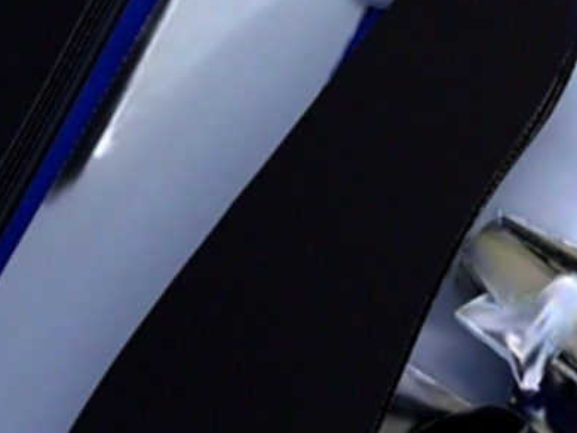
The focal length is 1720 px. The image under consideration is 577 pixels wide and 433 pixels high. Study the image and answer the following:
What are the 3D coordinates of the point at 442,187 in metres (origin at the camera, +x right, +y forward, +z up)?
(0.128, 1.422, 0.024)

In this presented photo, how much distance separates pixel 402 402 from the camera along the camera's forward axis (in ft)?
4.933

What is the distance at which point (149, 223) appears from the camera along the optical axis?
1580 millimetres

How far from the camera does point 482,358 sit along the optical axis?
1544 mm

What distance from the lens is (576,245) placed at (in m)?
1.563

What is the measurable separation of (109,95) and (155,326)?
0.309 meters

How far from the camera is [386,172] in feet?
4.695

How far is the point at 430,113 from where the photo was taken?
1.448m

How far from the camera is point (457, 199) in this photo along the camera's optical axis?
4.653ft

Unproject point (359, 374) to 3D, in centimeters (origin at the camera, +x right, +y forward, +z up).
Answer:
(5.7, 137.4, -12.6)

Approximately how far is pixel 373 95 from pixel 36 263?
352 millimetres

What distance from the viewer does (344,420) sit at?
1.363m

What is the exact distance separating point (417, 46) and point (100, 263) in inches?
13.87

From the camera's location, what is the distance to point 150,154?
1602 millimetres

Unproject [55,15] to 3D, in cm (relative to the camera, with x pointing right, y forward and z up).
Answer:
(-21.3, 160.0, 18.5)
